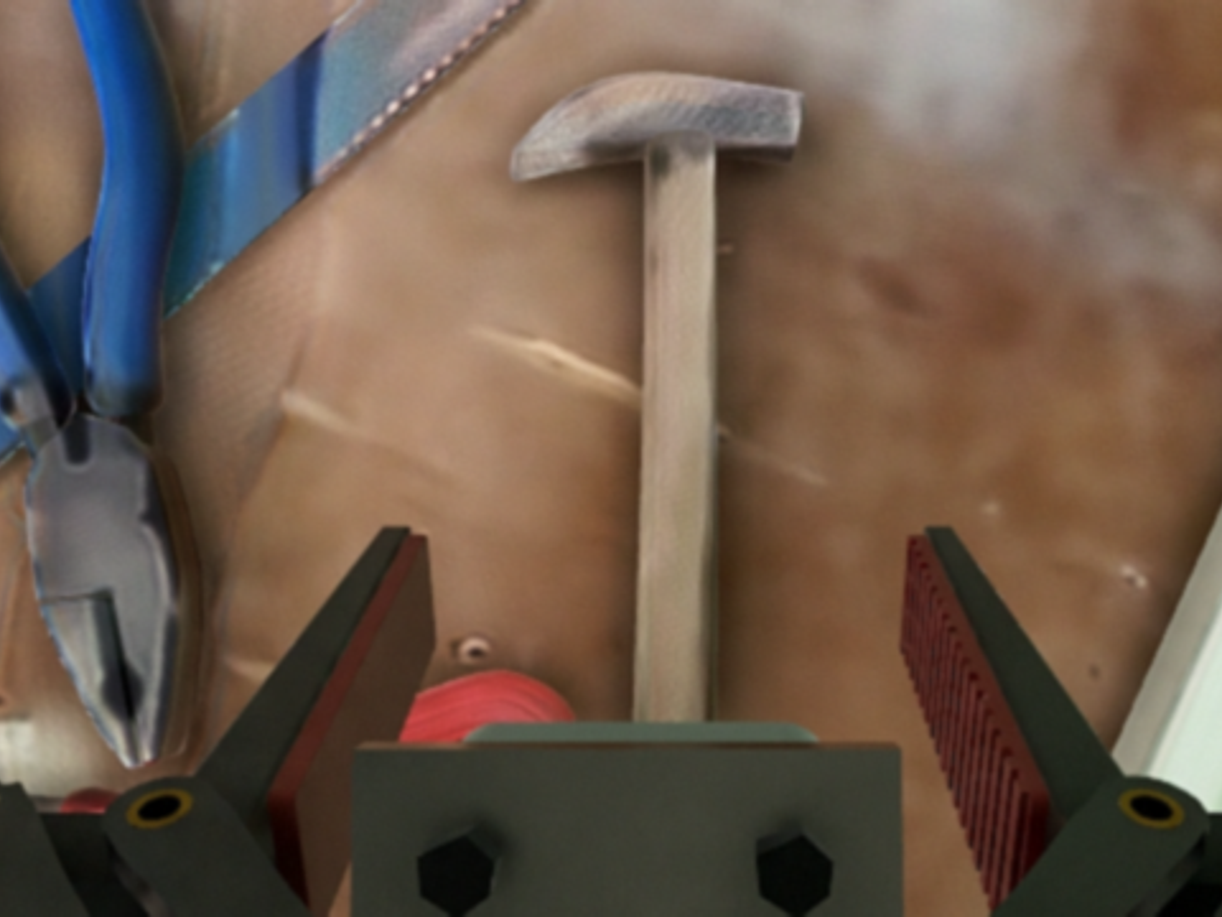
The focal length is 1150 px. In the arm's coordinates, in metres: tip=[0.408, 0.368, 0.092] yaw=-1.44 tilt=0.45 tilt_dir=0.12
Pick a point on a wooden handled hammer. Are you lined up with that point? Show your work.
Wooden handled hammer: pixel (678, 276)
Where the gripper would land: (670, 563)
Gap right in the picture: about 0.001 m
Gap up in the picture: about 0.064 m
Picture right, in the arm's axes = (cos(yaw), sin(yaw)) = (cos(-1.44), sin(-1.44)) = (0.130, -0.991)
Picture up, in the arm's axes = (-sin(yaw), cos(yaw)) = (0.991, 0.130)
Move = gap right * picture right + gap up * picture up = 0.001 * (0.130, -0.991) + 0.064 * (0.991, 0.130) = (0.064, 0.007) m
Target = tip + move = (0.408, 0.368) + (0.064, 0.007) = (0.472, 0.375) m
Length of the move = sqrt(0.064^2 + 0.007^2) = 0.064 m
Lined up (within 0.02 m)? 0.064 >= 0.02, so no
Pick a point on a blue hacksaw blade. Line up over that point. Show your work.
Blue hacksaw blade: pixel (360, 64)
Where the gripper would land: (670, 563)
Gap right in the picture: about -0.075 m
Gap up in the picture: about 0.119 m
Picture right, in the arm's axes = (cos(yaw), sin(yaw)) = (cos(-1.44), sin(-1.44)) = (0.130, -0.991)
Picture up, in the arm's axes = (-sin(yaw), cos(yaw)) = (0.991, 0.130)
Move = gap right * picture right + gap up * picture up = -0.075 * (0.130, -0.991) + 0.119 * (0.991, 0.130) = (0.108, 0.090) m
Target = tip + move = (0.408, 0.368) + (0.108, 0.090) = (0.516, 0.458) m
Length of the move = sqrt(0.108^2 + 0.090^2) = 0.141 m
Already lined up (within 0.02 m)? 0.141 >= 0.02, so no
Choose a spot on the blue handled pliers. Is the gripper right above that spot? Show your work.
Blue handled pliers: pixel (133, 523)
Where the gripper would land: (670, 563)
Gap right in the picture: about -0.119 m
Gap up in the picture: about 0.009 m
Picture right, in the arm's axes = (cos(yaw), sin(yaw)) = (cos(-1.44), sin(-1.44)) = (0.130, -0.991)
Picture up, in the arm's axes = (-sin(yaw), cos(yaw)) = (0.991, 0.130)
Move = gap right * picture right + gap up * picture up = -0.119 * (0.130, -0.991) + 0.009 * (0.991, 0.130) = (-0.007, 0.119) m
Target = tip + move = (0.408, 0.368) + (-0.007, 0.119) = (0.401, 0.487) m
Length of the move = sqrt((-0.007)^2 + 0.119^2) = 0.119 m
Lined up (within 0.02 m)? 0.119 >= 0.02, so no
